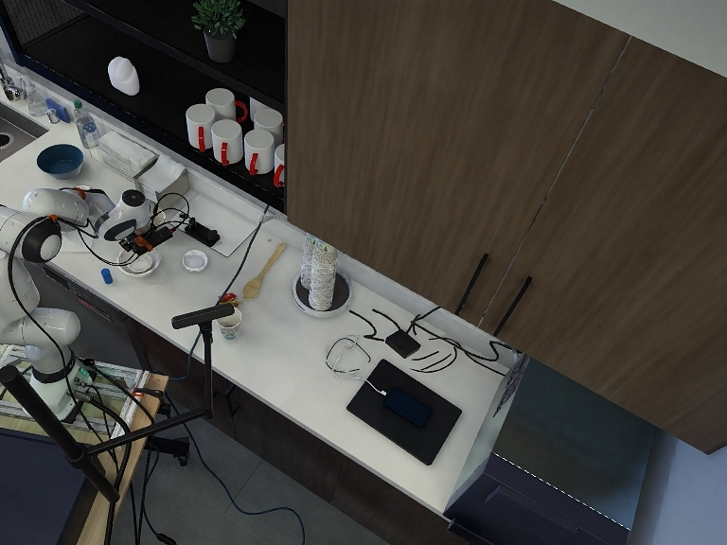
Q1. Based on this photo, what's the distance between the spot at 566,463 and the white board @ 209,209, in metres? Number only.
A1. 1.64

Q2. Based on this photo, what's the distance between the dark blue bowl @ 62,159 and the mug @ 257,165, in metres? Number only.
A2. 1.28

Q3. Based on this photo, what's the distance between the spot at 525,294 and the spot at 434,533, in metres? Number only.
A3. 1.13

